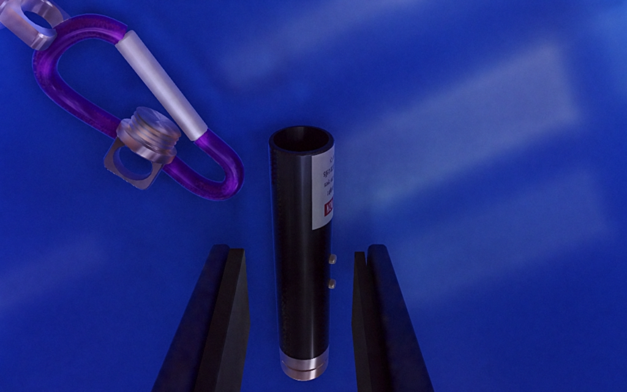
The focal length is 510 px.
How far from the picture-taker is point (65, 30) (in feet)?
0.289

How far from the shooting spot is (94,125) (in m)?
0.103

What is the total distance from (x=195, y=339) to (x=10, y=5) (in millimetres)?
62

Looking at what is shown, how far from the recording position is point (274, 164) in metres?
0.098

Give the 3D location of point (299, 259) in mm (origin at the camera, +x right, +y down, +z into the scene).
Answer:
(-3, 13, 107)

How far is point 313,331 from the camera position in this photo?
0.387 ft

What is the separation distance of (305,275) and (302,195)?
0.065ft

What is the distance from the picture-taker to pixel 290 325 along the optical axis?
117 mm

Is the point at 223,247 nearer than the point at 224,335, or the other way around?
the point at 224,335

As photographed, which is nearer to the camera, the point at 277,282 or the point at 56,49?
the point at 56,49

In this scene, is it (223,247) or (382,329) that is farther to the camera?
(223,247)

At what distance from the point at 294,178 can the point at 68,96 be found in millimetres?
46

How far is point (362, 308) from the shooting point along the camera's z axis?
9.2 cm

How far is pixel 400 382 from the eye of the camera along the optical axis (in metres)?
0.075

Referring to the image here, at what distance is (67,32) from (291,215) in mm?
51

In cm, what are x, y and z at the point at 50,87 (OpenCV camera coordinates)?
(-4.9, -2.0, 9.6)

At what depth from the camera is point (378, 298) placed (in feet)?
0.304
